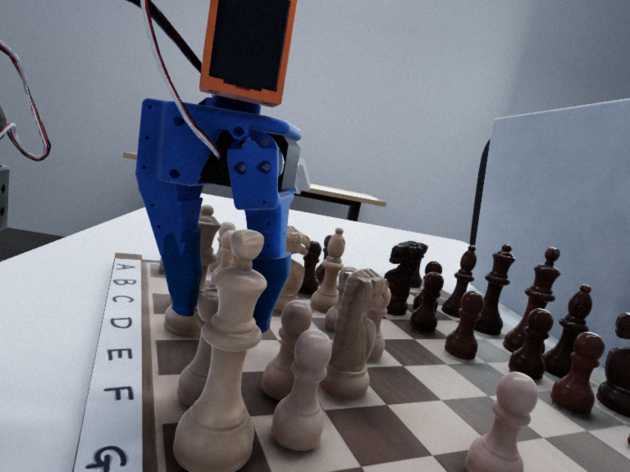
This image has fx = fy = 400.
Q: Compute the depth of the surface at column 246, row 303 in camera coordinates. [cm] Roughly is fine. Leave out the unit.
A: 15
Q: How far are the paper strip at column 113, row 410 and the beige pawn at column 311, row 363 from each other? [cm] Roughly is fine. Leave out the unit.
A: 9
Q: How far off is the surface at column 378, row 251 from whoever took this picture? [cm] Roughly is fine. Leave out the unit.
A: 77
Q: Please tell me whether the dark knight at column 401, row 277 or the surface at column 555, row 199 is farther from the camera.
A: surface at column 555, row 199
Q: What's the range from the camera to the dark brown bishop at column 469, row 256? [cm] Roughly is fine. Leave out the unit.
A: 41
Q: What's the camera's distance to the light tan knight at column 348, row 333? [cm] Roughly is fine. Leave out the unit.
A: 22
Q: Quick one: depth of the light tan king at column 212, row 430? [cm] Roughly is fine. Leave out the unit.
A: 15
